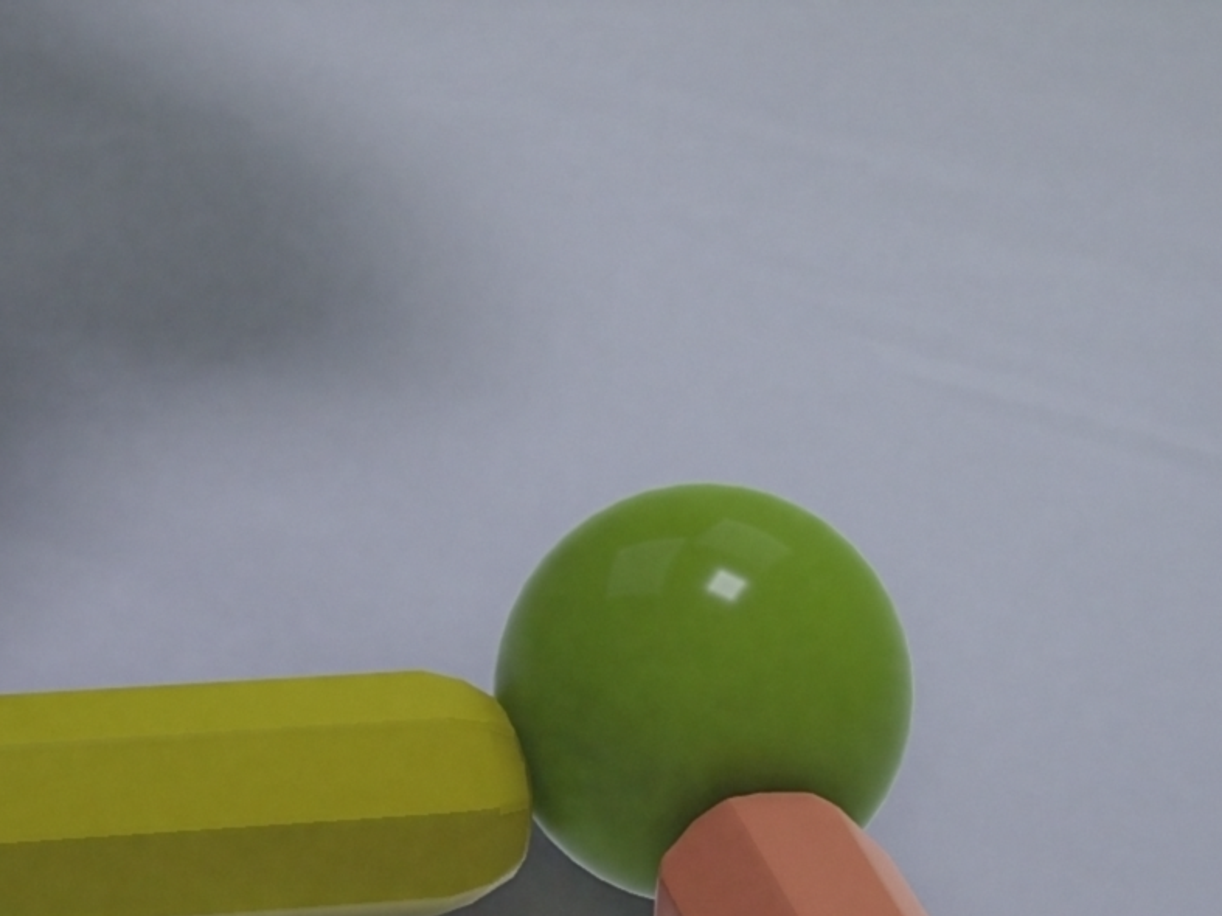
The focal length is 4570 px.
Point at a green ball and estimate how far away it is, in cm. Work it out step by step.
Location: (716, 674)
Edge pixels: (518, 737), (897, 613)
Size in pixels = sqrt((897 - 518)^2 + (737 - 613)^2) = 399 px
True size: about 3.2 cm
Distance = focal length * true size / size in pixels = 4570 * 3.2 / 399 = 36.7 cm
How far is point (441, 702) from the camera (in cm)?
35.9
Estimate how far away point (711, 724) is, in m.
0.35
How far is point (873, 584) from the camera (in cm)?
36.2
